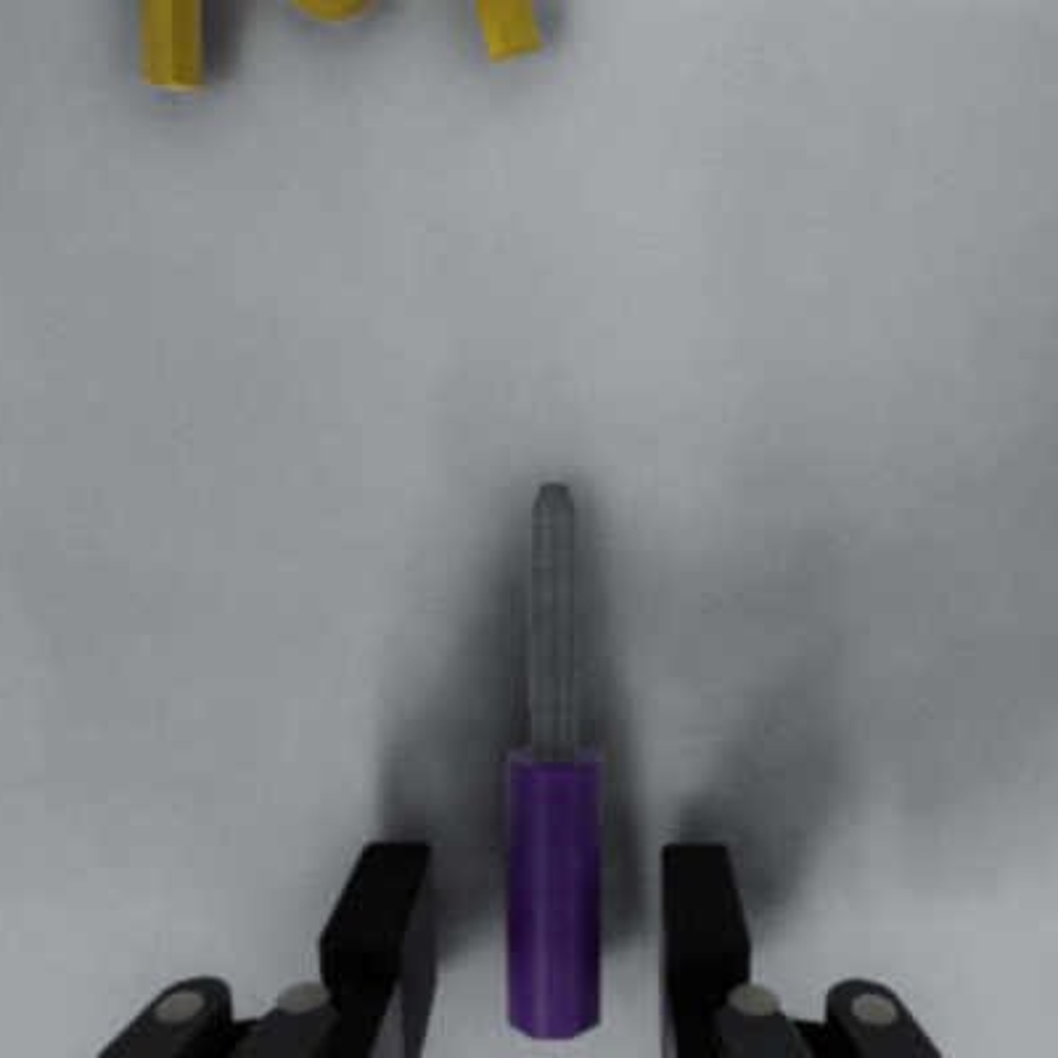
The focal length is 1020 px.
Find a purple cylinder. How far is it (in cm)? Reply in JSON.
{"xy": [569, 911], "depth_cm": 10.5}
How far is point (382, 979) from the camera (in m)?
0.094
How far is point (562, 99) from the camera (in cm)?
10.4
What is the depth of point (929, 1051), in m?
0.083
